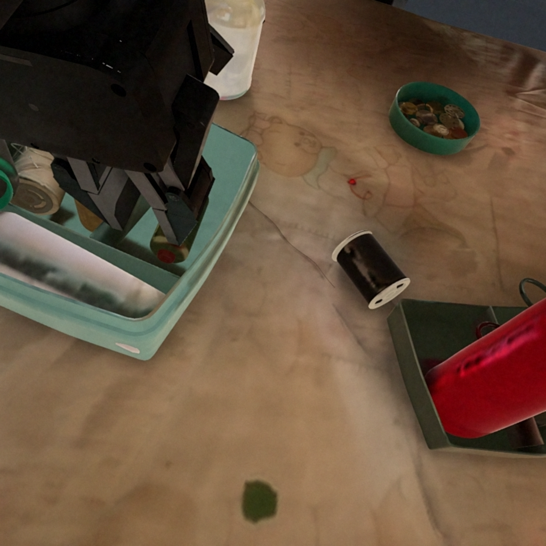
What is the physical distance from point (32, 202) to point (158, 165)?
178 mm

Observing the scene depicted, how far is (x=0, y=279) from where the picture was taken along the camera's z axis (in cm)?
20.3

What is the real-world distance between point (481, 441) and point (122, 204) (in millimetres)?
253

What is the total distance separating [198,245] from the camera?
0.998 ft

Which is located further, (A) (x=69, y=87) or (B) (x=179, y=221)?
(B) (x=179, y=221)

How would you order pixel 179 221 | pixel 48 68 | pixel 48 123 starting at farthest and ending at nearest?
pixel 179 221 > pixel 48 123 > pixel 48 68

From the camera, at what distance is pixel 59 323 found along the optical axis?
0.782 feet

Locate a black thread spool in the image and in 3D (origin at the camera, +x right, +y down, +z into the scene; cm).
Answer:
[376,275], at (6.7, 0.2, 28.3)

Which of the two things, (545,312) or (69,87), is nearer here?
(69,87)

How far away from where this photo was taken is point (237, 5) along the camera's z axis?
334 mm

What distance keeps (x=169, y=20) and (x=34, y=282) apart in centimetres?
16.0

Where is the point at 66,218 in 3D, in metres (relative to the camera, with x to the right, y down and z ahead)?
(-0.141, -0.037, 0.296)

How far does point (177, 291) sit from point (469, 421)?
0.171 m

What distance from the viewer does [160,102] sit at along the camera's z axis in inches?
5.26

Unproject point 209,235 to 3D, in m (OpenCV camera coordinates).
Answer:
(-0.045, -0.026, 0.310)

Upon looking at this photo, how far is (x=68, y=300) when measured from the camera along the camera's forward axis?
0.654 feet

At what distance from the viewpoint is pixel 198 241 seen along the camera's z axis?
306mm

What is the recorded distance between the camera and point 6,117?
0.479ft
